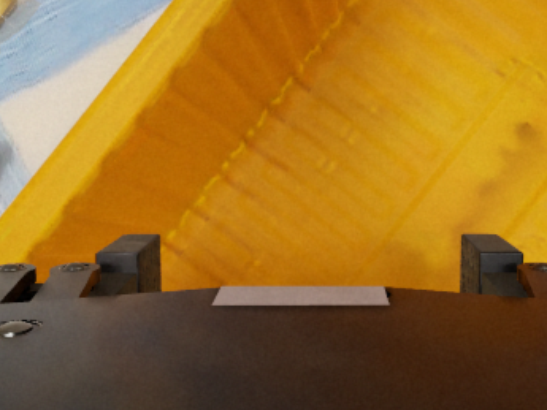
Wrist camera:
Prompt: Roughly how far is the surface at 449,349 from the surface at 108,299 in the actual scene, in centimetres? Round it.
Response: 4cm.

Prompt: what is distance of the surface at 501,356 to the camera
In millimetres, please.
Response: 67mm.

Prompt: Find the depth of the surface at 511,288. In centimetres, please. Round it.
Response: 12cm.

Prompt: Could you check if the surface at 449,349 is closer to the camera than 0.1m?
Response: Yes.

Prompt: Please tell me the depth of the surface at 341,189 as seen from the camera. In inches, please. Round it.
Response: 10in.

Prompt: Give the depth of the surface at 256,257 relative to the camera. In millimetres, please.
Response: 258mm.

